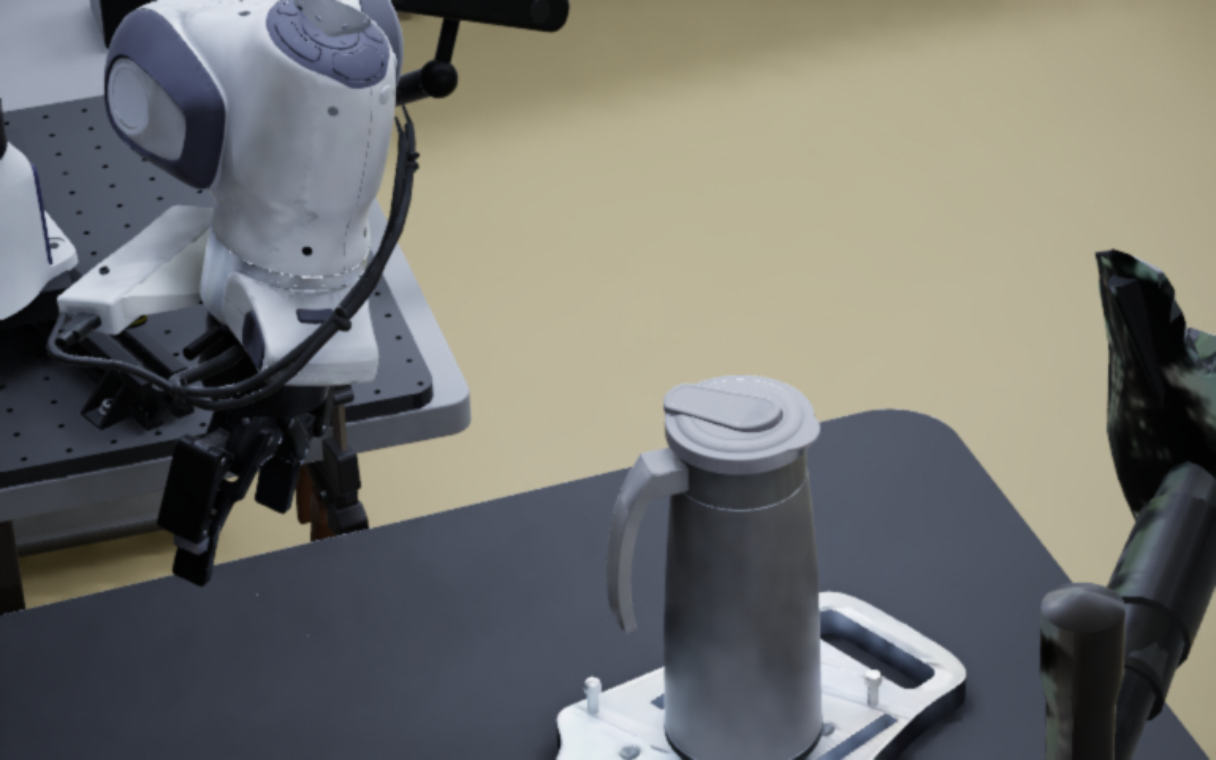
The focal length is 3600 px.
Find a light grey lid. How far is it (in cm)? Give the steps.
Location: (722, 407)
Edge pixels: (665, 425), (819, 425)
Apparent size = 819 - 665 = 154 px
Real size ≈ 8.9 cm
Depth = focal length × real size / apparent size = 3600 × 8.9 / 154 = 208.1 cm
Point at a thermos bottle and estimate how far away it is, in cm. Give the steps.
Location: (762, 675)
Edge pixels: (609, 606), (818, 600)
Apparent size = √((818 - 609)² + (606 - 600)²) = 209 px
Real size ≈ 12.4 cm
Depth = focal length × real size / apparent size = 3600 × 12.4 / 209 = 213.6 cm
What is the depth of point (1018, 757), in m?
2.218
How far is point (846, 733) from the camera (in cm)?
221.1
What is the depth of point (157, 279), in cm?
199.8
